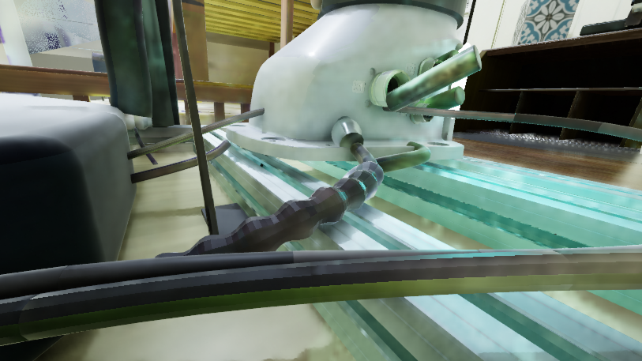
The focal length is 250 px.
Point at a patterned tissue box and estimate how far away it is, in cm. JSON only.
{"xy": [550, 17], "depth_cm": 68.3}
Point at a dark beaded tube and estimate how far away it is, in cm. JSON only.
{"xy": [273, 229], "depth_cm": 7.7}
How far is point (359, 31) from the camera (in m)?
0.169
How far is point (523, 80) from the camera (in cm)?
91.3
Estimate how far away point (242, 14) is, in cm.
182.4
